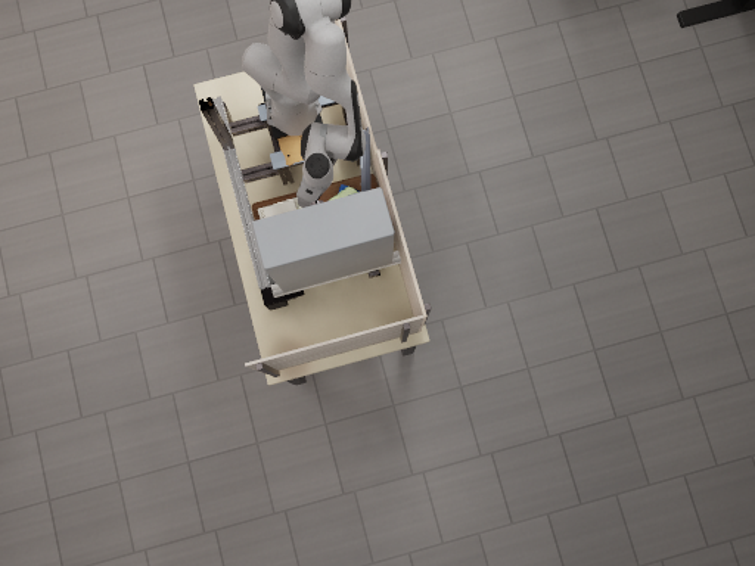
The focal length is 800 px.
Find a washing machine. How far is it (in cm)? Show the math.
Position in the image: (359, 223)
Edge pixels: (261, 259), (392, 224)
Apparent size = √((392 − 261)² + (259 − 224)²) = 136 px
Real size ≈ 37.6 cm
Depth = focal length × real size ÷ apparent size = 800 × 37.6 ÷ 136 = 221.2 cm
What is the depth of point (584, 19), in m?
3.791
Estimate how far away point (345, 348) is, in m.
2.668
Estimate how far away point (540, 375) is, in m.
3.512
